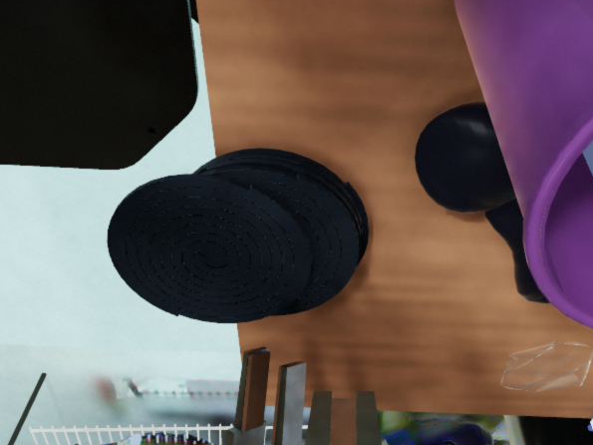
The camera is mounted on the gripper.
Measured only along the gripper's pointing direction, how far away from the fingertips is the black ridged disc at (212, 240)? Answer: Approximately 21.1 cm.
Tell me the gap between the fingertips and the clear plastic wrapper at (521, 363). Answer: About 34.0 cm from the clear plastic wrapper at (521, 363).
Measure the gap from the fingertips to pixel (267, 200). Answer: I estimate 20.8 cm.
Along the line the hand is pointing, how far ahead of the fingertips does pixel (562, 88) lie? Answer: I'd say 4.2 cm.
Camera view: pixel (535, 116) left or right of the gripper? Answer: Right for pixel (535, 116).
what correction lines the end effector up with pixel (562, 88)? horizontal and vertical Answer: It needs 5.1 cm right and 6.3 cm up.
For the black ridged disc at (212, 240), what's the left/right correction for the gripper? Answer: 7.8 cm left to line up with the black ridged disc at (212, 240).
